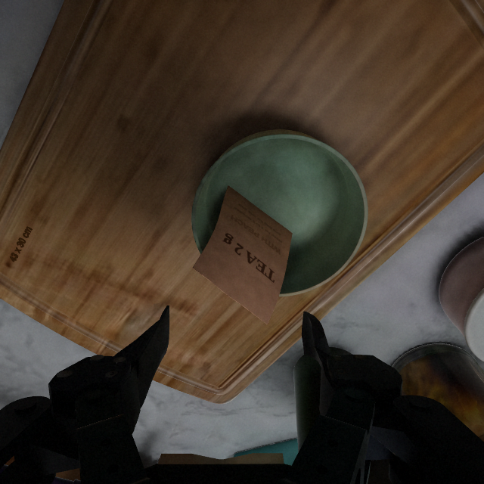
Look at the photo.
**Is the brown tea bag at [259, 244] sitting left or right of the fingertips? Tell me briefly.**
Right!

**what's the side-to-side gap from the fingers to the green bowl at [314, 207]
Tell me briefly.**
5.9cm to the right, more or less.

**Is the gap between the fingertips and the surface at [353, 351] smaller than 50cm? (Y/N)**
Y

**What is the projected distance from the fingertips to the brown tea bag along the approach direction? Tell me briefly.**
About 5.7cm, forward only.

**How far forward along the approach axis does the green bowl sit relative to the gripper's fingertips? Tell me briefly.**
8.0cm in the pointing direction.

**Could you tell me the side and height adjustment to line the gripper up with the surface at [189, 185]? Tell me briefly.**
3.8cm to the left and 8.0cm up.

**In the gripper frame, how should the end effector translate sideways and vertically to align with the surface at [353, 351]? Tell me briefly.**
Shift 12.3cm to the right and 9.5cm down.

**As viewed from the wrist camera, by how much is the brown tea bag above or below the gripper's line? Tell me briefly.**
Nudge it 3.7cm up.

